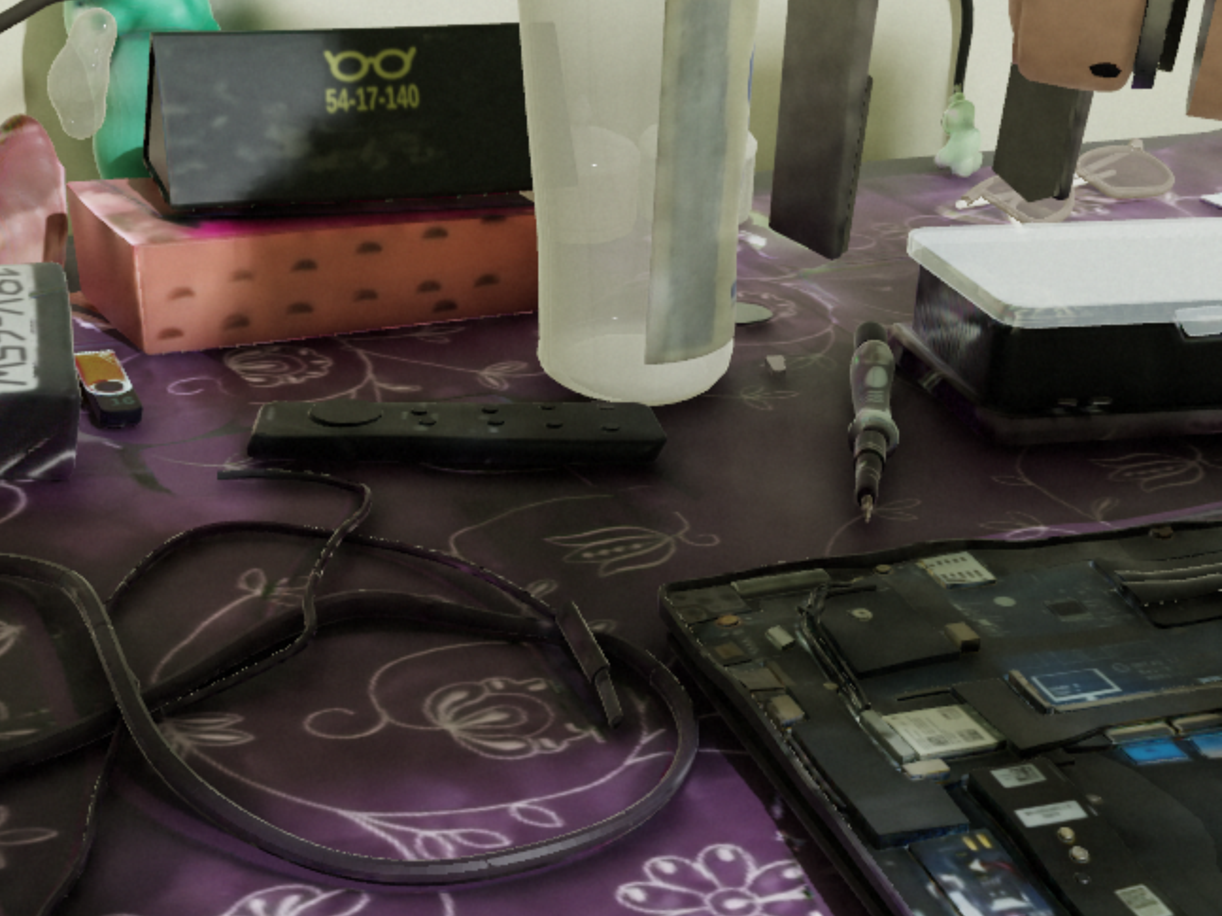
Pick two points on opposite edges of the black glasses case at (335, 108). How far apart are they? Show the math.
Real span: about 7.1 cm
Edges: (334, 28), (338, 201)
Span in pixels = sqrt((338 - 334)^2 + (201 - 28)^2) = 173 px
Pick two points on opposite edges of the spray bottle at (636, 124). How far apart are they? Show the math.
Real span: about 7.7 cm
Edges: (527, 116), (747, 133)
Span in pixels = sqrt((747 - 527)^2 + (133 - 116)^2) = 221 px
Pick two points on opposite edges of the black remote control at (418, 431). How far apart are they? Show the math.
Real span: about 13.8 cm
Edges: (253, 429), (666, 434)
Span in pixels = sqrt((666 - 253)^2 + (434 - 429)^2) = 413 px
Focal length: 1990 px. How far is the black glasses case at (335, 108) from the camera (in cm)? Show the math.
Distance from the camera = focal length * real span / span in pixels = 1990 * 7.1 / 173 = 81.7 cm
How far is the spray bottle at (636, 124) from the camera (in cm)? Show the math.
Distance from the camera = focal length * real span / span in pixels = 1990 * 7.7 / 221 = 69.3 cm
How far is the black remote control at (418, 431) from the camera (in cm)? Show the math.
Distance from the camera = focal length * real span / span in pixels = 1990 * 13.8 / 413 = 66.5 cm
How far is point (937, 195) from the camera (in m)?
0.97
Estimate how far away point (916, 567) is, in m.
0.57
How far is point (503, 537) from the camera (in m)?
0.62
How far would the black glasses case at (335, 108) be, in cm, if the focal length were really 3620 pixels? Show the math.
Distance from the camera = focal length * real span / span in pixels = 3620 * 7.1 / 173 = 148.6 cm
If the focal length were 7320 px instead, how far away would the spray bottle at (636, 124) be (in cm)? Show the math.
Distance from the camera = focal length * real span / span in pixels = 7320 * 7.7 / 221 = 255.0 cm
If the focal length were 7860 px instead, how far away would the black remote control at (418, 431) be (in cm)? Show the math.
Distance from the camera = focal length * real span / span in pixels = 7860 * 13.8 / 413 = 262.6 cm
